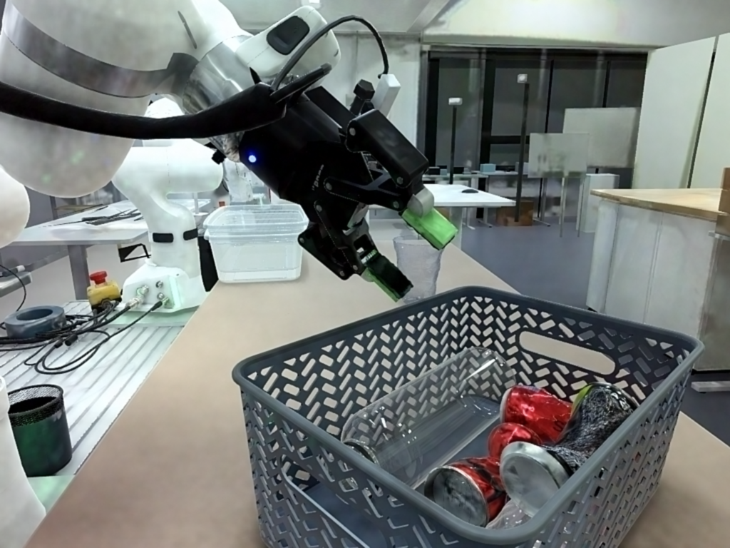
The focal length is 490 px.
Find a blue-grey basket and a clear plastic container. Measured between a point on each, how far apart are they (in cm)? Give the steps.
Blue-grey basket: pixel (299, 527), depth ≈ 30.7 cm
Clear plastic container: pixel (240, 257), depth ≈ 99.2 cm
Difference across the image ≈ 28.5 cm
Depth difference = 99.2 − 30.7 = 68.5 cm
Total distance = √(difference across the image² + depth difference²) = √(28.5² + 68.5²) = 74.2 cm
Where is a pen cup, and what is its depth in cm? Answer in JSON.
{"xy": [46, 444], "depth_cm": 63.3}
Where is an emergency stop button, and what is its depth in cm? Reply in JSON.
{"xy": [108, 292], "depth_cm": 122.3}
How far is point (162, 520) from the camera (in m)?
0.377
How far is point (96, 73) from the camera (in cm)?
31.5
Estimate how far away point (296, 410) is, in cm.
38.6
